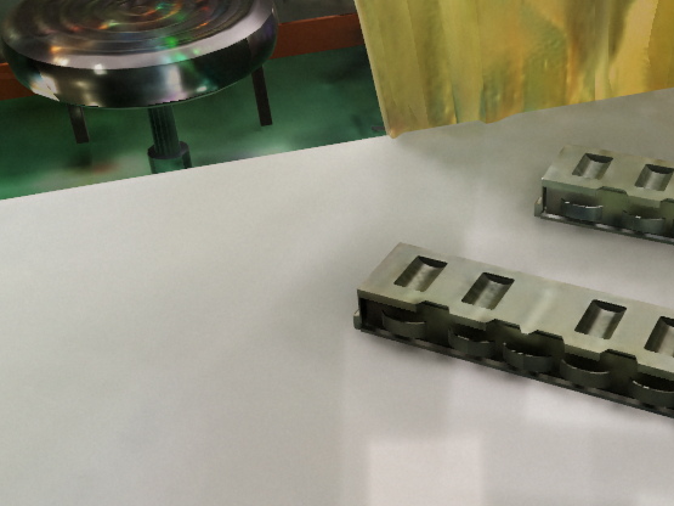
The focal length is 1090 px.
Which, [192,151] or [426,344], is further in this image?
[192,151]

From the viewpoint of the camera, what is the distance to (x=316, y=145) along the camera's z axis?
6.325ft

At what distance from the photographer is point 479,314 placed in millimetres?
340

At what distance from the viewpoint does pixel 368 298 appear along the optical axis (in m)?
0.357

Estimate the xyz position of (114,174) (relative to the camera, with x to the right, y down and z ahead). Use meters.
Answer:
(-0.365, -0.128, 1.889)

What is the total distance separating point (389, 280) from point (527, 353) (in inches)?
2.08

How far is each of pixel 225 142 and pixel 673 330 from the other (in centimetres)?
166.6

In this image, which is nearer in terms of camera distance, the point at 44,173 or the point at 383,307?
the point at 383,307

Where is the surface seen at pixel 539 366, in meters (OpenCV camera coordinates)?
(0.063, 0.035, 0.335)

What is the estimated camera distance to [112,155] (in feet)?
6.380

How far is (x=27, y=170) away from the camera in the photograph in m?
1.918

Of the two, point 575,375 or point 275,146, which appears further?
point 275,146

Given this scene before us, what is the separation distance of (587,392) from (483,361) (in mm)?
35

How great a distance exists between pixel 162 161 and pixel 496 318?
1046 millimetres

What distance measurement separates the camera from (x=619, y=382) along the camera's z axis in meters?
0.325

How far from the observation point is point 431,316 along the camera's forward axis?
0.351 meters

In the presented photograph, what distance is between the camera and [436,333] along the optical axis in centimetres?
35.4
